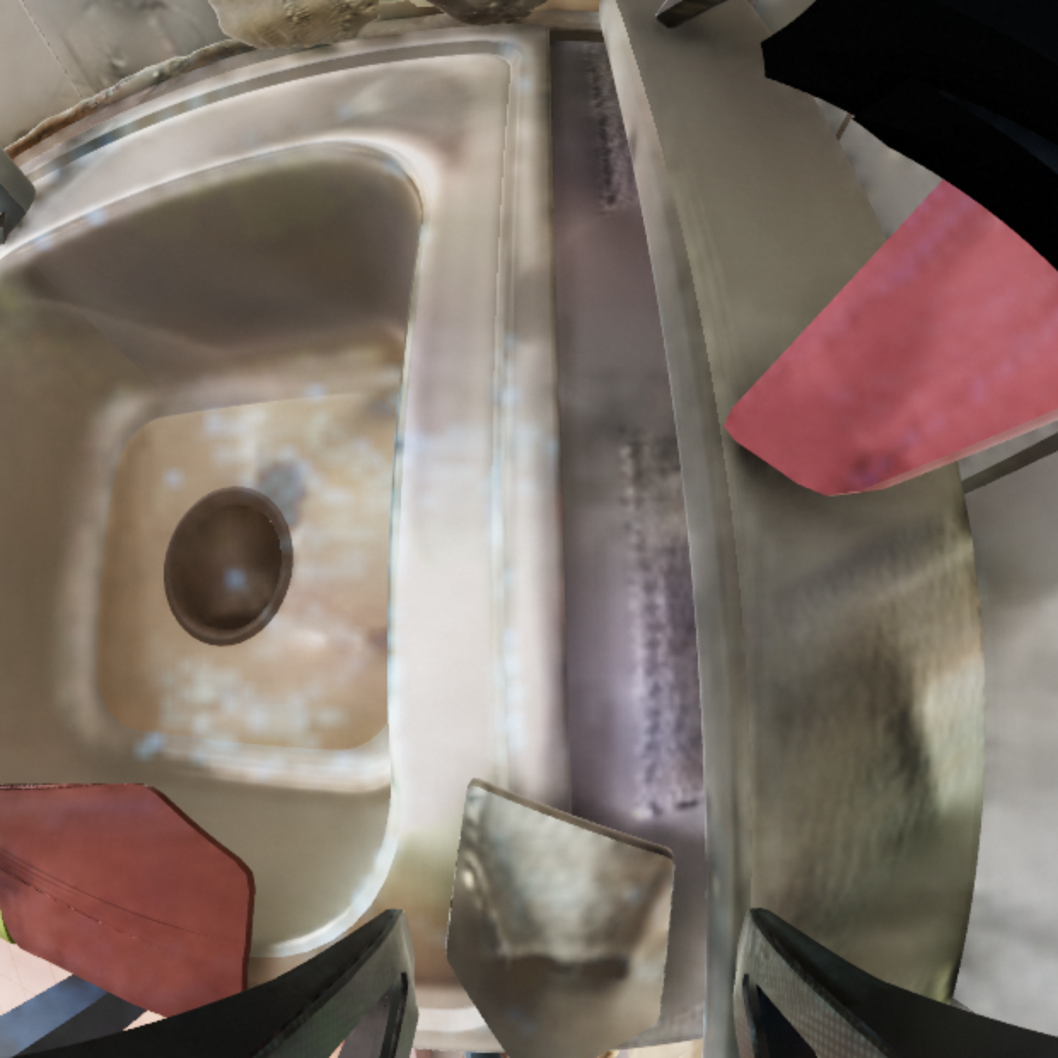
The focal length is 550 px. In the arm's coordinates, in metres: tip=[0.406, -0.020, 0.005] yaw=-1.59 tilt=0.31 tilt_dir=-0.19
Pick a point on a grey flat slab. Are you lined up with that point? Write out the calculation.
Grey flat slab: pixel (598, 924)
Where the gripper would land: (564, 890)
Offset right in the picture ≈ 0.008 m
Offset up in the picture ≈ -0.008 m
Picture right, in the arm's axes = (cos(yaw), sin(yaw)) = (cos(-1.59), sin(-1.59)) = (-0.019, -1.000)
Picture up, in the arm's axes = (-sin(yaw), cos(yaw)) = (1.000, -0.019)
Move = offset right × picture right + offset up × picture up = 0.008 × (-0.019, -1.000) + (-0.008) × (1.000, -0.019) = (-0.008, -0.008) m
Target = tip + move = (0.406, -0.020) + (-0.008, -0.008) = (0.398, -0.028) m
Length of the move = √((-0.008)² + (-0.008)²) = 0.011 m
Lined up (within 0.02 m)? 0.011 < 0.02, so yes
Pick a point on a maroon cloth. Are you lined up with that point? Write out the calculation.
Maroon cloth: pixel (169, 930)
Where the gripper would land: (564, 890)
Offset right in the picture ≈ -0.116 m
Offset up in the picture ≈ -0.035 m
Picture right, in the arm's axes = (cos(yaw), sin(yaw)) = (cos(-1.59), sin(-1.59)) = (-0.019, -1.000)
Picture up, in the arm's axes = (-sin(yaw), cos(yaw)) = (1.000, -0.019)
Move = offset right × picture right + offset up × picture up = -0.116 × (-0.019, -1.000) + (-0.035) × (1.000, -0.019) = (-0.033, 0.117) m
Target = tip + move = (0.406, -0.020) + (-0.033, 0.117) = (0.373, 0.097) m
Length of the move = √((-0.033)² + 0.117²) = 0.122 m
Lined up (within 0.02 m)? 0.122 ≥ 0.02, so no
